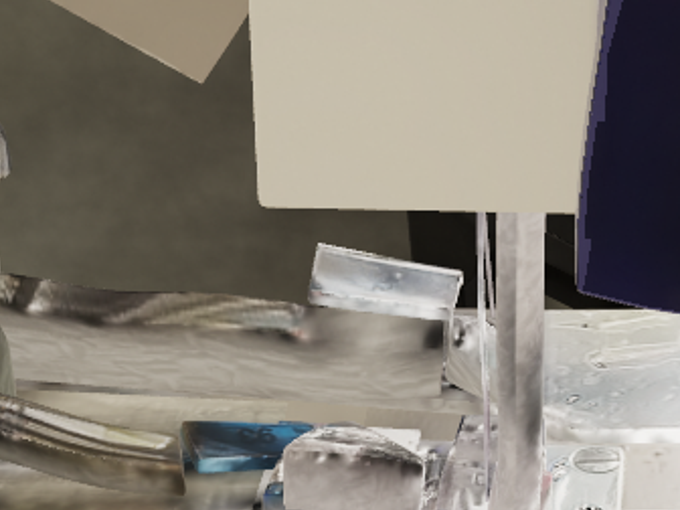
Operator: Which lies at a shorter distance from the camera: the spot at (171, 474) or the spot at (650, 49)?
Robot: Looking at the spot at (171, 474) and the spot at (650, 49), the camera sits closer to the spot at (650, 49).
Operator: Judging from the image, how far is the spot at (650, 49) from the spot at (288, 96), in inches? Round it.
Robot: A straight line from the spot at (650, 49) to the spot at (288, 96) would be 2 in long.
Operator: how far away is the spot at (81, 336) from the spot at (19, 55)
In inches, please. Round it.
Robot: The spot at (19, 55) and the spot at (81, 336) sit about 8 in from each other.
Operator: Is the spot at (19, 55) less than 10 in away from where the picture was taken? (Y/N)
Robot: N
